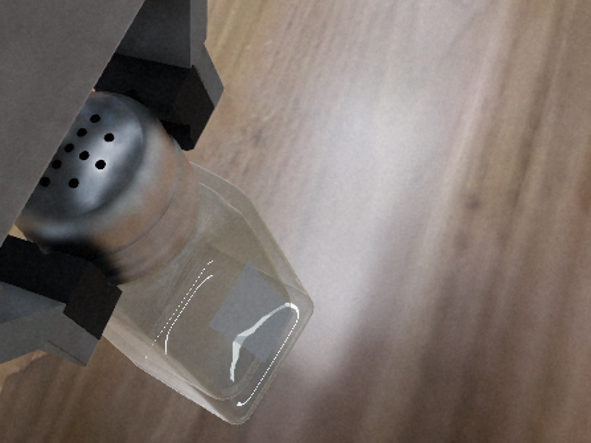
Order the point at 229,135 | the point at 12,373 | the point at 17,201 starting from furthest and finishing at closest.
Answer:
the point at 229,135, the point at 12,373, the point at 17,201

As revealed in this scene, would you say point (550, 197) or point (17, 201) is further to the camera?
point (550, 197)

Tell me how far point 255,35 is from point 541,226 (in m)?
0.134

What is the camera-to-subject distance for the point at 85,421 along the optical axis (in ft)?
0.823

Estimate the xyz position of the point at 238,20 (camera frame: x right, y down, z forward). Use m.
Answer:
(-0.023, -0.082, 0.306)

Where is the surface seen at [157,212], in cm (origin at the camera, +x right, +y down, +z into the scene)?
(-2.4, -0.2, 13.3)

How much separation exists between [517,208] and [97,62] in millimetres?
182

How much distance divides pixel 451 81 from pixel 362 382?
0.113 metres

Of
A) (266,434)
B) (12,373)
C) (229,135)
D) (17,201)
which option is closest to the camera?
(17,201)

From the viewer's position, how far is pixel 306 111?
0.927 ft

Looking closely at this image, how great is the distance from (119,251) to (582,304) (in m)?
0.157

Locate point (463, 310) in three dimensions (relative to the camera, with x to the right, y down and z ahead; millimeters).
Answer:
(53, 28, 241)

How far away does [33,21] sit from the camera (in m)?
0.087

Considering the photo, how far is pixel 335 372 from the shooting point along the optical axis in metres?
0.241

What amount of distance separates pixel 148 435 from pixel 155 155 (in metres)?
0.141

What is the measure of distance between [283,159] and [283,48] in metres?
0.050

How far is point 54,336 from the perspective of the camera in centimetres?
12.3

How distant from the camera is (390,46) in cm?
28.7

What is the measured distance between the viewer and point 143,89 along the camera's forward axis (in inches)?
5.54

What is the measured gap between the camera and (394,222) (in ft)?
0.846

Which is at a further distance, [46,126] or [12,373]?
[12,373]

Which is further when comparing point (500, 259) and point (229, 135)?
point (229, 135)

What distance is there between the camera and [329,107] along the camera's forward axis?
281mm
